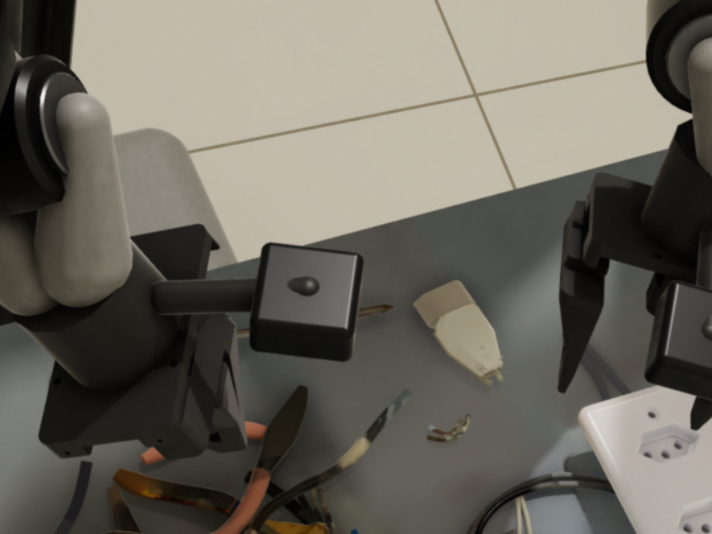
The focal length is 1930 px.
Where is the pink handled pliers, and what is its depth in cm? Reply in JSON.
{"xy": [294, 408], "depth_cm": 104.3}
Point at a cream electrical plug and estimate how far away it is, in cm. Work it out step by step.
Location: (483, 355)
Opposite edges: (434, 289), (493, 375)
Apparent size = sqrt((493 - 434)**2 + (375 - 289)**2) = 104 px
Actual size ~ 5.9 cm
Depth = focal length * actual size / apparent size = 1930 * 5.9 / 104 = 109.5 cm
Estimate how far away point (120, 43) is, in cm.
206.3
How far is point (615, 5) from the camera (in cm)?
220.7
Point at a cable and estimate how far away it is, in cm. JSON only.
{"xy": [351, 455], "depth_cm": 103.5}
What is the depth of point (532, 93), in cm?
212.4
